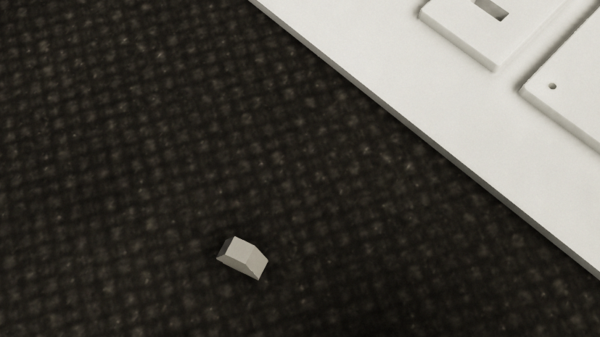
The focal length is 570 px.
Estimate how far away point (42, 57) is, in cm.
30.9
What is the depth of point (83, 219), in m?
0.276
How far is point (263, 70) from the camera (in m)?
0.303
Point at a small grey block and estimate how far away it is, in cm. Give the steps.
Pixel: (249, 258)
Endpoints: (222, 246), (264, 267)
Size in the image = √((264 - 222)² + (267 - 246)²) = 47 px
True size ≈ 2.1 cm
Depth = focal length × true size / size in the image = 570 × 2.1 / 47 = 25.5 cm
